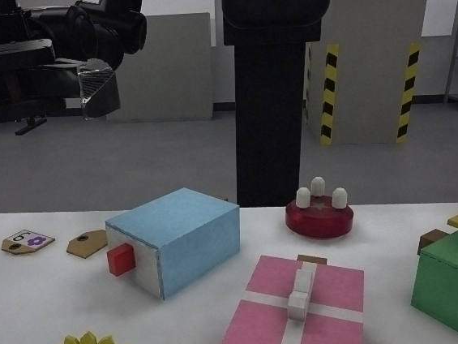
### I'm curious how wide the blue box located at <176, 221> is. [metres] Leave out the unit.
0.135

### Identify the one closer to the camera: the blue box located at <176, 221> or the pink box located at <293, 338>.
pink box

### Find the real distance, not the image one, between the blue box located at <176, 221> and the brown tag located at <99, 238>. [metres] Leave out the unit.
0.128

